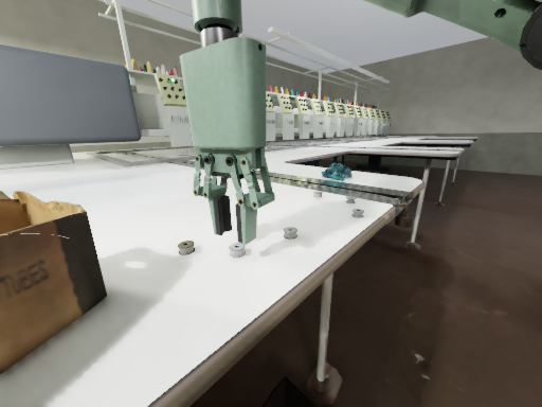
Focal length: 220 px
The photo places the point at x=127, y=184 at a depth of seventy-three centimetres.
The photo places the point at x=376, y=197 at a depth of fifty-three centimetres.
The photo places the point at x=162, y=120 at a depth of one hundred seventy-three centimetres.
The photo places the point at x=129, y=189 at a depth of sixty-seven centimetres.
